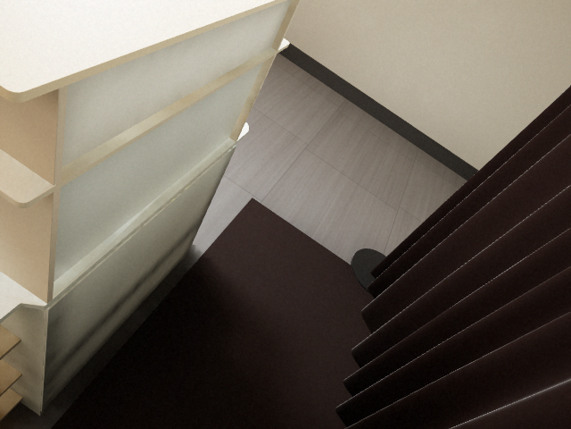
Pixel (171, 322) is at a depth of 1258 mm.
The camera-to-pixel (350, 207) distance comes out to 2034 mm.
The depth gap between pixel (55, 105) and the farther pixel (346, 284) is 1308 mm.
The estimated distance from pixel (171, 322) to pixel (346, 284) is 734 mm.
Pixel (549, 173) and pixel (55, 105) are 1089 mm apart.
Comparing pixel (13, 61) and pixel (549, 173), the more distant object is pixel (549, 173).
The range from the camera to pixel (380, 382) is 1135 mm.
